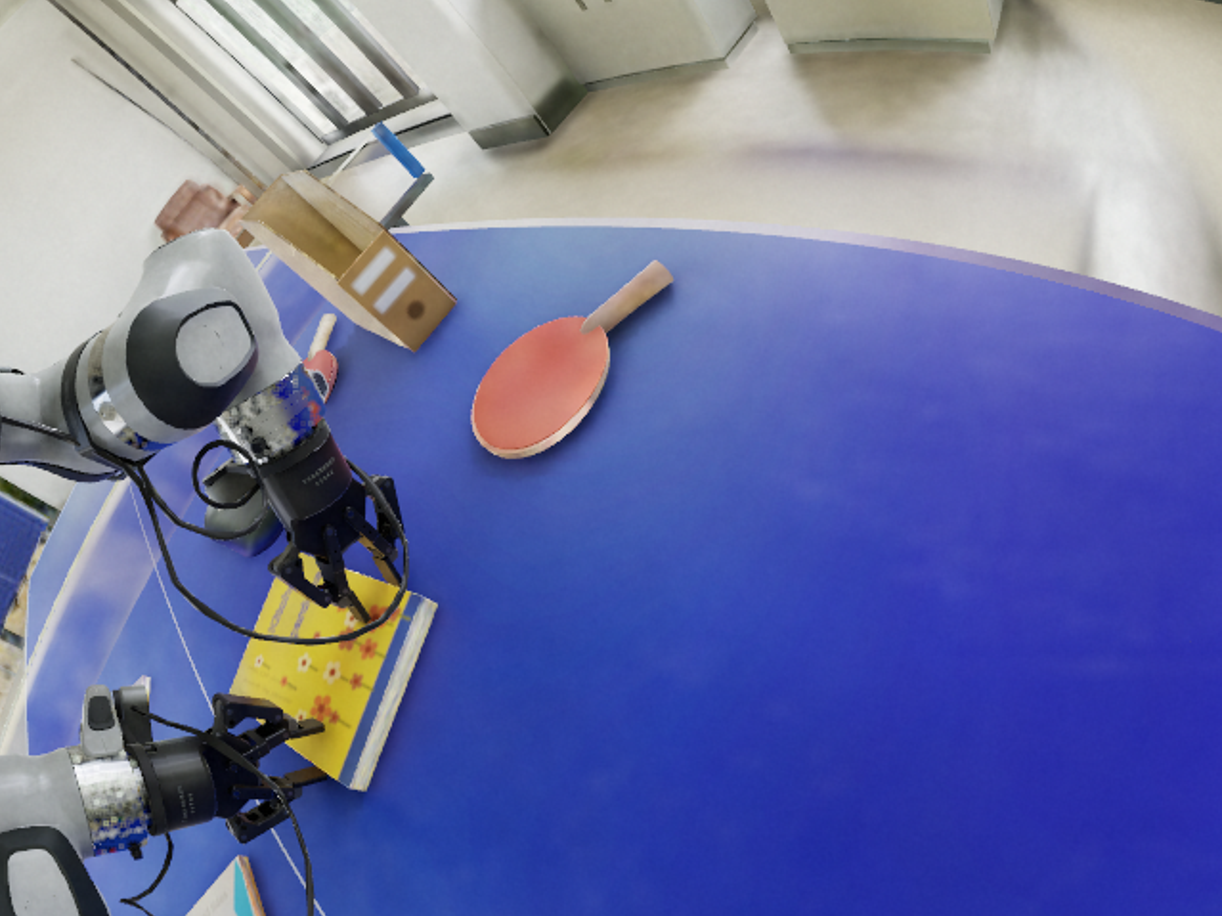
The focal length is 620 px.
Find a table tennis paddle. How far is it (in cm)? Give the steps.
Position in the image: (517, 427)
Endpoints: (483, 445), (662, 265)
Apparent size = √((662 - 483)² + (445 - 265)²) = 254 px
Actual size ≈ 24.6 cm
Depth = focal length × actual size / apparent size = 620 × 24.6 / 254 = 60.0 cm
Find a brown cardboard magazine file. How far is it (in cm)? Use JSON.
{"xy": [312, 245], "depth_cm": 83.3}
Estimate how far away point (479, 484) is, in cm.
59.3
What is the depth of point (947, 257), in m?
0.41
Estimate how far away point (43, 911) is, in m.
0.24
